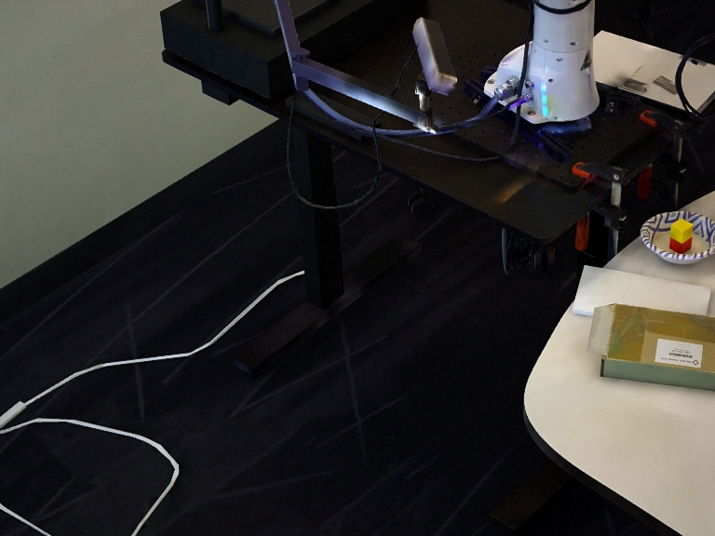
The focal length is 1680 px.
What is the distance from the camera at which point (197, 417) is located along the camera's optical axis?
3926 millimetres

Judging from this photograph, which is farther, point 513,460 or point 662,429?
point 513,460

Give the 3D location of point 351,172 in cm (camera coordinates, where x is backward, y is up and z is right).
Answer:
(-465.6, 26.5, -1.7)

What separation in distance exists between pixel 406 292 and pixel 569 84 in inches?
48.89

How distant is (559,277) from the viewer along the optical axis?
4265mm

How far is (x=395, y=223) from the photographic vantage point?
14.657 feet

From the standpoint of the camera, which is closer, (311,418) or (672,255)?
(672,255)

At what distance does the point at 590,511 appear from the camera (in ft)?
11.96

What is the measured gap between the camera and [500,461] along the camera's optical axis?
12.384 feet

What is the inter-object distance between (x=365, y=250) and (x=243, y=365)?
1.906ft

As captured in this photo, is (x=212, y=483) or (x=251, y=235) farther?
(x=251, y=235)

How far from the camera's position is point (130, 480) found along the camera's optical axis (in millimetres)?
3776

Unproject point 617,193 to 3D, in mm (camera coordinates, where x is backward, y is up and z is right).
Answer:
(-3054, 136, 474)

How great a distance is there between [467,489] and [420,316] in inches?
23.36

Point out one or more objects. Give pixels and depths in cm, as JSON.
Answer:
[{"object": "brown cardboard package", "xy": [650, 350], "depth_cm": 285.4}]

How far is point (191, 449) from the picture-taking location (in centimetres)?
384.4

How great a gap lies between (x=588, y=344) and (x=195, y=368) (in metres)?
1.42

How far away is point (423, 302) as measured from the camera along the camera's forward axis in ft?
13.82
